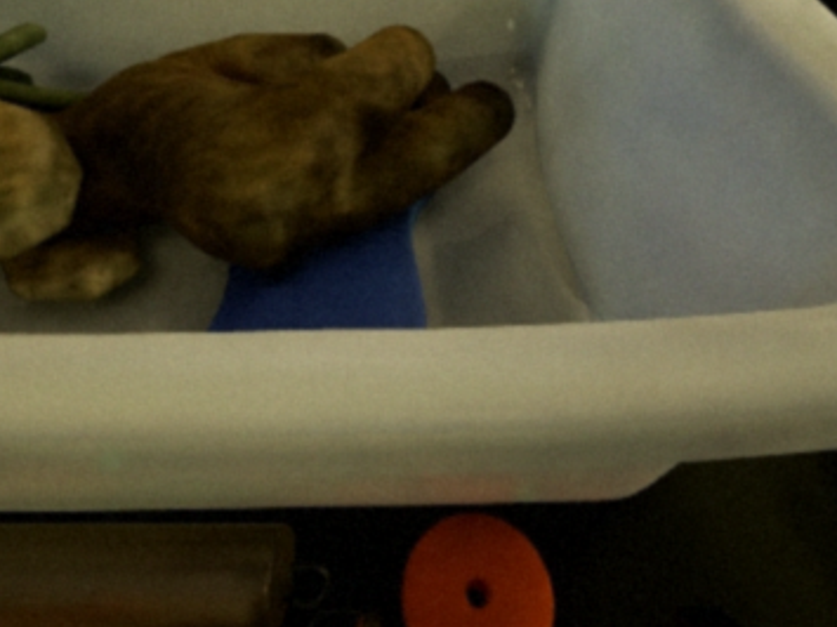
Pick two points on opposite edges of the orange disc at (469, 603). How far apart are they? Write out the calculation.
True size ≈ 3.4 cm
Edge pixels: (401, 603), (553, 603)
Size in the image = 553 - 401 = 152 px
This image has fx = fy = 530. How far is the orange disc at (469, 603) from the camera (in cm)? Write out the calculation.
Depth = focal length * true size / size in the image = 530 * 3.4 / 152 = 11.9 cm
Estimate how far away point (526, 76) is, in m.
0.28
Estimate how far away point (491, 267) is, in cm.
19.4
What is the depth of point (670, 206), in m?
0.14
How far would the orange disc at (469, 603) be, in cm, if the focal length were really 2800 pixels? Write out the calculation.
Depth = focal length * true size / size in the image = 2800 * 3.4 / 152 = 62.6 cm
